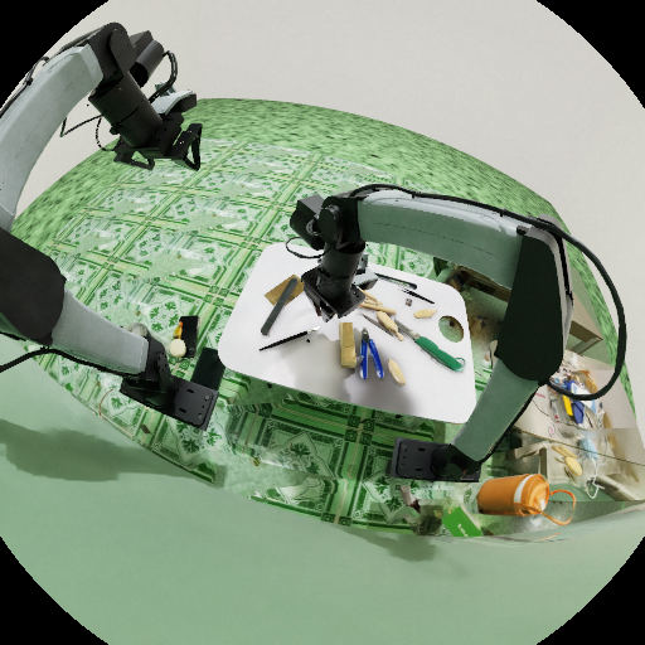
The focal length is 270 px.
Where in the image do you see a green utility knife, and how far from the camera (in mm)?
(421, 342), 573 mm

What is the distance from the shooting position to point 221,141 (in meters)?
1.594

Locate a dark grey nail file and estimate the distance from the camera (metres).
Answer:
(271, 318), 0.559 metres

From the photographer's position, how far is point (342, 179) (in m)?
1.421

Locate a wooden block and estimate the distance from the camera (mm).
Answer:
(352, 362), 513 mm

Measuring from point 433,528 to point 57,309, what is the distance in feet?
3.013

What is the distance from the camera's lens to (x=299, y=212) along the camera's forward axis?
1.262ft

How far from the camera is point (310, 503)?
58.5 cm

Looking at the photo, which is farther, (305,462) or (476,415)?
(305,462)

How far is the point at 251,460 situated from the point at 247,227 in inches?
35.98

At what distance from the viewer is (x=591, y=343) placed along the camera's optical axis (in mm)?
721

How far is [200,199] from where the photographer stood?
116.1cm

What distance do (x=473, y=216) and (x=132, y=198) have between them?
165.3 centimetres

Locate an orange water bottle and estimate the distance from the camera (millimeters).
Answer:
[490,496], 508 millimeters

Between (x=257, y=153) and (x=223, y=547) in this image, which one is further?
(x=257, y=153)

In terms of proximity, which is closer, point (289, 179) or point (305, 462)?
point (305, 462)

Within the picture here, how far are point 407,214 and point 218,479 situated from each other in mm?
716

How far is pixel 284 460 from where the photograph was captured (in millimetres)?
638

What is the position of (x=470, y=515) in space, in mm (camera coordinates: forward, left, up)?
(586, -462, -604)

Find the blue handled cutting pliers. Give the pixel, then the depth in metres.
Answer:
(372, 342), 0.561 metres

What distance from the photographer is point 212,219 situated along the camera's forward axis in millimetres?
1084

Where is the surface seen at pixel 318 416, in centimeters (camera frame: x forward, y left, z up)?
(71.6, 1.2, -26.3)
